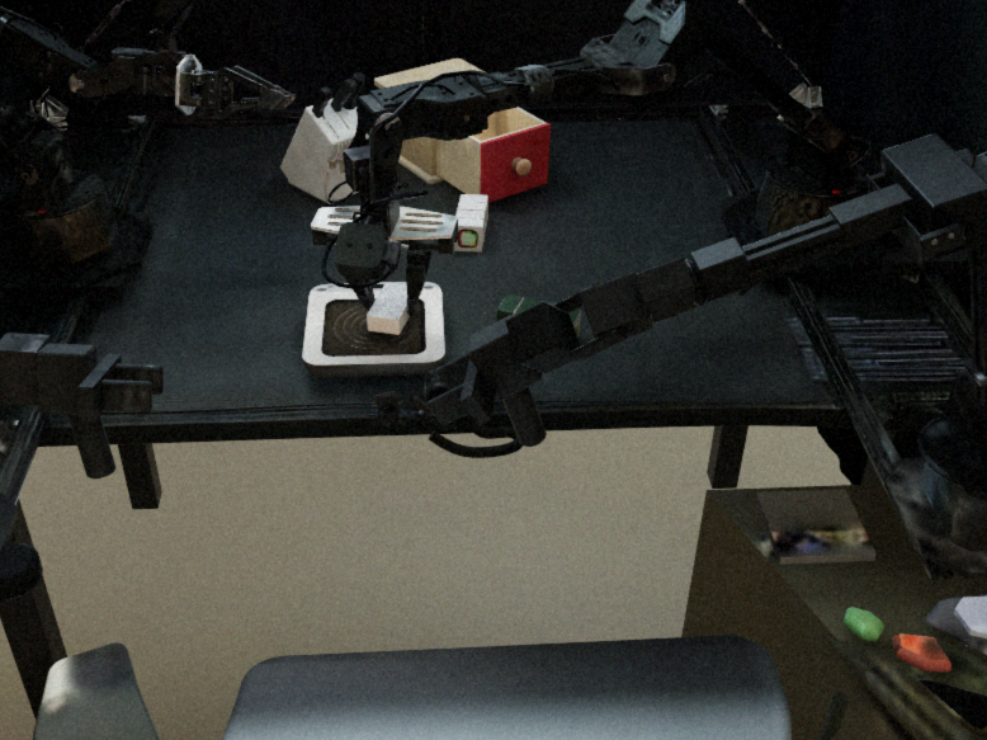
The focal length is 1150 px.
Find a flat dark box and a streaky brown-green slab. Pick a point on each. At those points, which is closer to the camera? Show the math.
Flat dark box: pixel (818, 512), depth ≈ 134.5 cm
Streaky brown-green slab: pixel (921, 715), depth ≈ 112.5 cm
Comparison: 112.5 < 134.5
Closer: streaky brown-green slab
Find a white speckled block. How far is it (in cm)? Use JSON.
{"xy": [388, 316], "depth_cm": 125.0}
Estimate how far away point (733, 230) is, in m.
1.463
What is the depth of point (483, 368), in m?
0.911
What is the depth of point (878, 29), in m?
1.592
